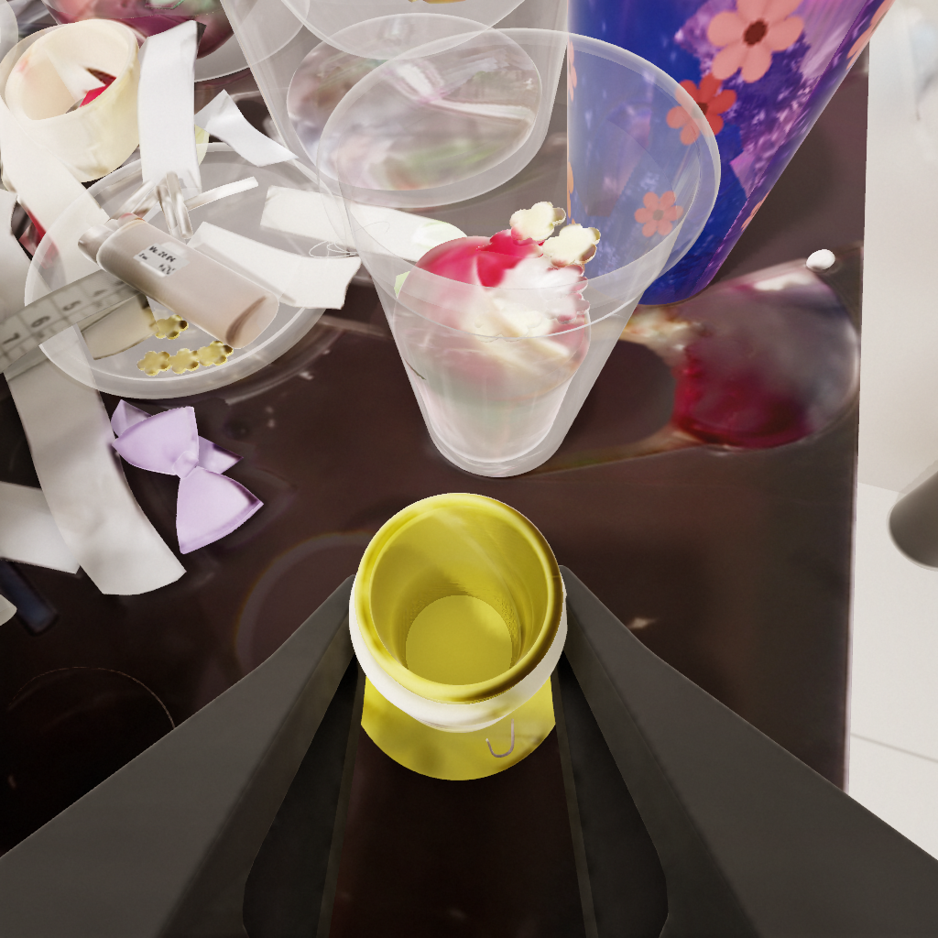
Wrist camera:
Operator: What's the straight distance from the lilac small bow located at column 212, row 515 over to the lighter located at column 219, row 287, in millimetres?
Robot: The lilac small bow located at column 212, row 515 and the lighter located at column 219, row 287 are 78 mm apart.
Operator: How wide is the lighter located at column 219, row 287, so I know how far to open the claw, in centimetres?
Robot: The estimated width of the lighter located at column 219, row 287 is 2.3 cm.
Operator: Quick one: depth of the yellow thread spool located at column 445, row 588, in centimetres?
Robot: The distance between the lens and the yellow thread spool located at column 445, row 588 is 13.7 cm.
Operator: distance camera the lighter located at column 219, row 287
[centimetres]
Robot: The lighter located at column 219, row 287 lies at roughly 19.4 cm from the camera.
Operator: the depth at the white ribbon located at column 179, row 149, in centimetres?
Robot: From where the picture was taken, the white ribbon located at column 179, row 149 is about 23.1 cm away.
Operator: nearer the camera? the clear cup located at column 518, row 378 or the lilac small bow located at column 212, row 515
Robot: Of the clear cup located at column 518, row 378 and the lilac small bow located at column 212, row 515, nearest the camera position is the clear cup.
